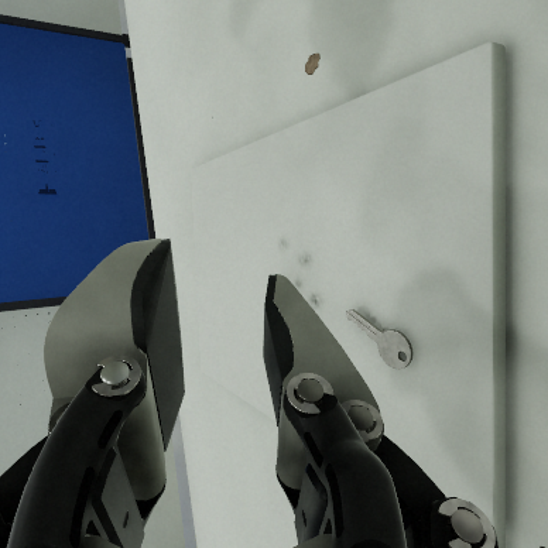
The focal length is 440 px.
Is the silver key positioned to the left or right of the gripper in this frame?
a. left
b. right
b.
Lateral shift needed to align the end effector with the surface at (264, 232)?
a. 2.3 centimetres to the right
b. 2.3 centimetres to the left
a.
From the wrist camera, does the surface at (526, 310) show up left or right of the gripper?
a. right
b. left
a.
